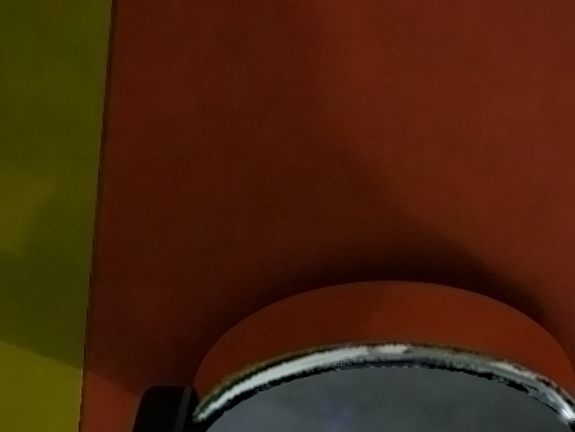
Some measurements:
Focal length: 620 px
Quick one: depth of the point at x=105, y=246? around 94 mm
Judge whether the point at x=126, y=303 lies more than 210 mm away from the camera. Write 1 for yes and 0 for no. 0
Quick check: how far is the point at x=289, y=30 from the point at x=492, y=246? around 43 mm
